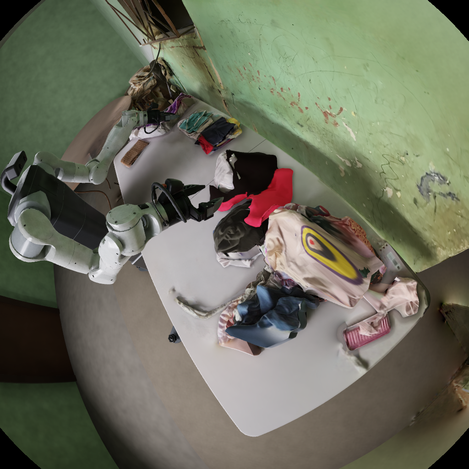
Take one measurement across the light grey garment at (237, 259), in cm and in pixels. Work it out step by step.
Physical size ~ 12.5 cm
Edges: (218, 260), (255, 259)
Size in pixels = sqrt((255 - 218)**2 + (260 - 259)**2) = 37 px
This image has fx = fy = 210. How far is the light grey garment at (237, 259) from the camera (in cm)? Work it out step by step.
Distance = focal length * physical size / size in pixels = 210 * 12.5 / 37 = 70.9 cm
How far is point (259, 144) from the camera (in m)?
0.821
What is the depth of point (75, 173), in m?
0.710
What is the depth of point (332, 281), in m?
0.439
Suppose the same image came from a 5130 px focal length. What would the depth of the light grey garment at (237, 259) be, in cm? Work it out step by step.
Distance = focal length * physical size / size in pixels = 5130 * 12.5 / 37 = 1733.1 cm
